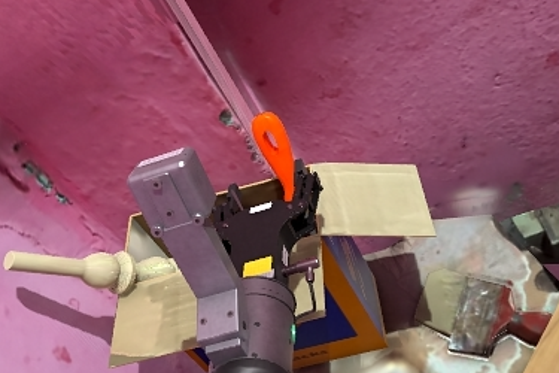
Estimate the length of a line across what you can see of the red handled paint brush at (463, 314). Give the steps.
True size ≈ 14.3 cm
Opposite edges: (419, 301), (540, 337)
Size in the image = sqrt((540 - 419)^2 + (337 - 301)^2) = 126 px
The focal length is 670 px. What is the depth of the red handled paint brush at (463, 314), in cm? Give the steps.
Distance from the camera = focal length * true size / size in the image = 670 * 14.3 / 126 = 76.0 cm
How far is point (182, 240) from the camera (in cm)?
43.1
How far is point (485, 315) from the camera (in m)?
0.76
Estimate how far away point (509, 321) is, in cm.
74.2
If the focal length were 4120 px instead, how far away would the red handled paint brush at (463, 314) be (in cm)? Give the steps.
Distance from the camera = focal length * true size / size in the image = 4120 * 14.3 / 126 = 467.6 cm
